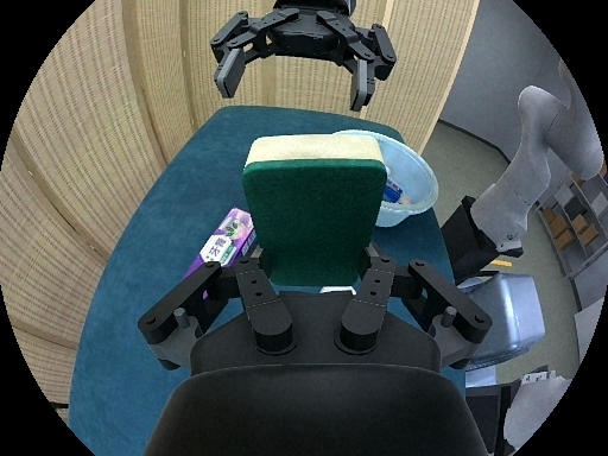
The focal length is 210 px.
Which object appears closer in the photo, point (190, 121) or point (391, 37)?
point (391, 37)

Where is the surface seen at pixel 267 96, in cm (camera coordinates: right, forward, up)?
(-19.1, 96.4, 69.1)

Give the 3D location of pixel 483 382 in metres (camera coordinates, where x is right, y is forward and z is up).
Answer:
(0.724, 0.468, -0.624)

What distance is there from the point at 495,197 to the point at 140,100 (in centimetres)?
113.2

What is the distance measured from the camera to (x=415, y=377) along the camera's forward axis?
2.3cm

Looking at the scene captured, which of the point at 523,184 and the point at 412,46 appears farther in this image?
the point at 412,46

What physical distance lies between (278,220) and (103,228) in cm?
100.6

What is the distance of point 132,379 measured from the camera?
18.9 cm

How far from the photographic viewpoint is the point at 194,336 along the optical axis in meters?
0.066

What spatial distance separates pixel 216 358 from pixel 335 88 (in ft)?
3.933

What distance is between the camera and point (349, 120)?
0.697 meters

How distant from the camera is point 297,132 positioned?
0.600 m

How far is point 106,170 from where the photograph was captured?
1.772ft

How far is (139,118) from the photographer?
1.810ft

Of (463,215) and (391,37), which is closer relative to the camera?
(463,215)

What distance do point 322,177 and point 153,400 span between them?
36.6 centimetres

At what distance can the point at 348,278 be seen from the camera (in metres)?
0.155

